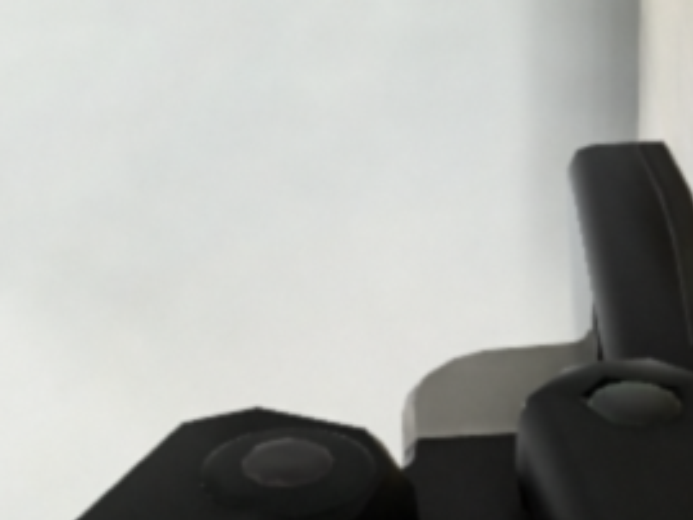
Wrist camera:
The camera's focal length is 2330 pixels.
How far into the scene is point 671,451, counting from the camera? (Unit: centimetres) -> Roughly 11.8 centimetres from the viewpoint.
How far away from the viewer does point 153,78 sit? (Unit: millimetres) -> It's about 268 millimetres away.
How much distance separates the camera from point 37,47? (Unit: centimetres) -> I'd say 26.7 centimetres.
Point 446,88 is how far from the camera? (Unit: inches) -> Roughly 10.6 inches.
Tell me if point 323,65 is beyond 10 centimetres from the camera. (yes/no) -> yes
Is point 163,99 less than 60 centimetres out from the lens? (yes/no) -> yes
